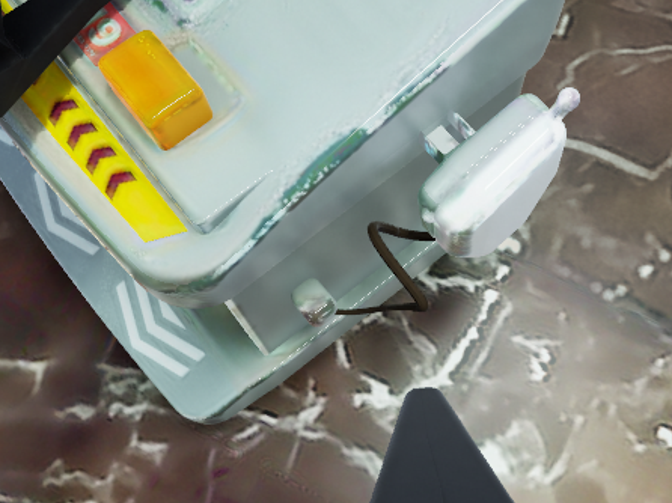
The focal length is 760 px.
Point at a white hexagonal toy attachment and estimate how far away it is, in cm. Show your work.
Position in the image: (508, 148)
Endpoints: (435, 239), (579, 95)
Apparent span = √((579 − 435)² + (239 − 95)²) = 204 px
Real span ≈ 5.7 cm
Depth = focal length × real span / apparent span = 760 × 5.7 / 204 = 21.2 cm
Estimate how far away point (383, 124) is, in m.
0.201
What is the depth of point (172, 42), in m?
0.215
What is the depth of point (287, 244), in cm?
22.0
